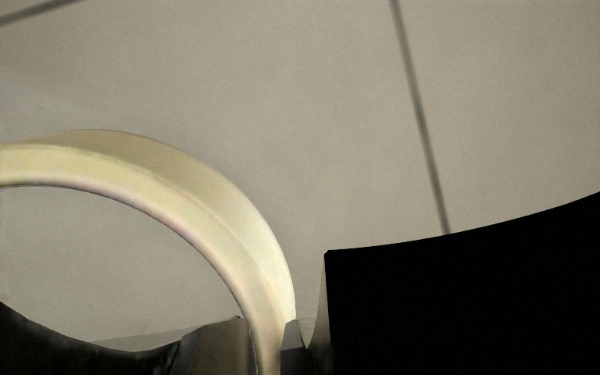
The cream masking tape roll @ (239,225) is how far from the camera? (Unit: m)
0.09 m.
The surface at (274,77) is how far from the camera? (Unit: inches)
6 in.
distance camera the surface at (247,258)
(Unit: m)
0.08 m.
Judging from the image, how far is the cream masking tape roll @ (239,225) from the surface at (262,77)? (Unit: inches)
3 in.
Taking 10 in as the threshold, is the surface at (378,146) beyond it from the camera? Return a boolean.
False
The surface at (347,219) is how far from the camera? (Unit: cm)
16 cm.
